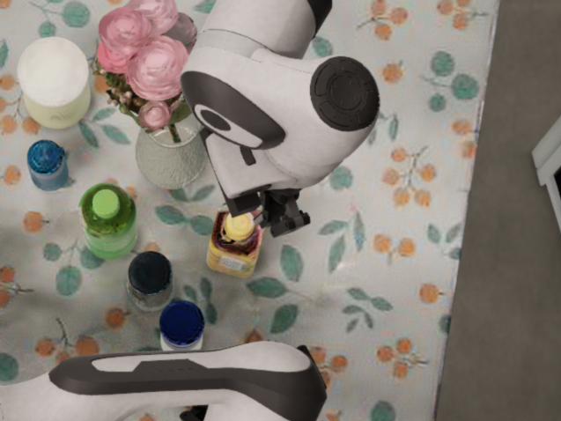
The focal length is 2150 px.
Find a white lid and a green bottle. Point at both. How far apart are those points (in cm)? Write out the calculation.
White lid: pixel (60, 67), depth ≈ 242.3 cm
Green bottle: pixel (114, 233), depth ≈ 235.3 cm
Difference across the image ≈ 20.0 cm
Depth difference = 242.3 - 235.3 = 7.0 cm
Straight-line distance = sqrt(difference across the image^2 + depth difference^2) = sqrt(20.0^2 + 7.0^2) = 21.2 cm
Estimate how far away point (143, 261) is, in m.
2.412
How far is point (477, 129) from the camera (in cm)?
257.9
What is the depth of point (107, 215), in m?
2.314
